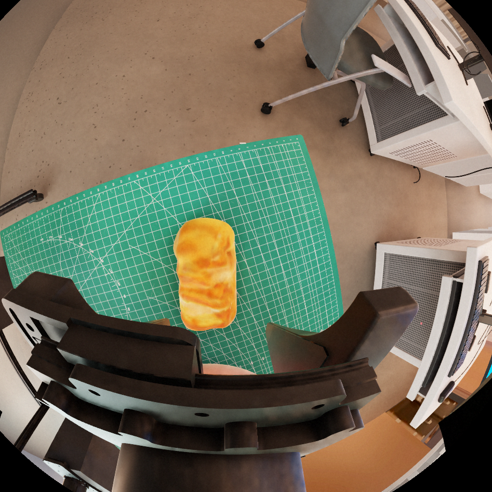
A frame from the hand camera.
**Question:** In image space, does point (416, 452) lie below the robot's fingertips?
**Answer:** Yes.

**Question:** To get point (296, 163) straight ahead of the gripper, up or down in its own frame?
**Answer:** Shift up.

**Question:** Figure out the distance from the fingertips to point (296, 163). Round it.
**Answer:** It's 21 centimetres.

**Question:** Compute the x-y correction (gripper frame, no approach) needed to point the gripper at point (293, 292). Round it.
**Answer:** Move 9 centimetres right and 5 centimetres down.

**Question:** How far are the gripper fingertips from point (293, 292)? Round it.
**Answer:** About 14 centimetres from point (293, 292).

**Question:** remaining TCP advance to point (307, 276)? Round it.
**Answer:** About 10 centimetres, forward only.

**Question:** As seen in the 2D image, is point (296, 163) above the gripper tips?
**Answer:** Yes.

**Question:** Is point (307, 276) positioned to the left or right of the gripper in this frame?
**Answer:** Right, no doubt.

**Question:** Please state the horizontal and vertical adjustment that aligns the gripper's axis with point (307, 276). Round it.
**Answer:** The gripper should go 11 centimetres right and 3 centimetres down.

